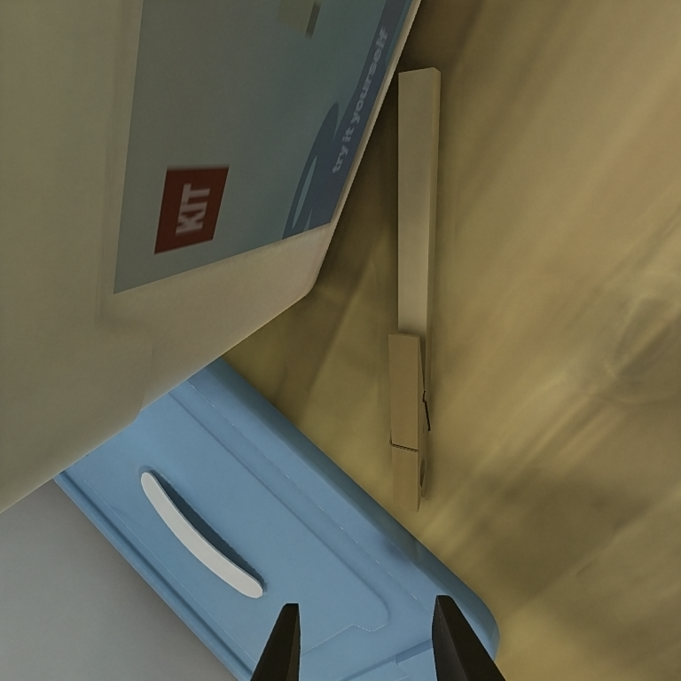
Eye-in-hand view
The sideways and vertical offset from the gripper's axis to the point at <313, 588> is 2.2cm to the left and 14.6cm down.
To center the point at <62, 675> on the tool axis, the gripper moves 20.9cm to the left and 25.1cm down.
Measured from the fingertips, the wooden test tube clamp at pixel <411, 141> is 14.0cm away.
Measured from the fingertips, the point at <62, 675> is 34.7cm away.
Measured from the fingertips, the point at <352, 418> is 11.5cm away.
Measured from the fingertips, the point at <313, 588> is 18.3cm away.
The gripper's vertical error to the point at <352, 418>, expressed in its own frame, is 2.5cm down.
